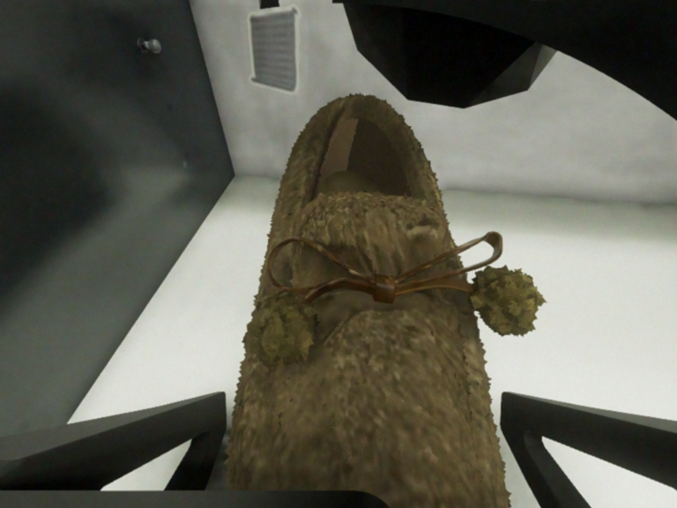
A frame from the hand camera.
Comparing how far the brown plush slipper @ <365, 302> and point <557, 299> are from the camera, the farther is point <557, 299>.
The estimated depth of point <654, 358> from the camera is 15.7 centimeters.
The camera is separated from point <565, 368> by 15.4 centimeters.
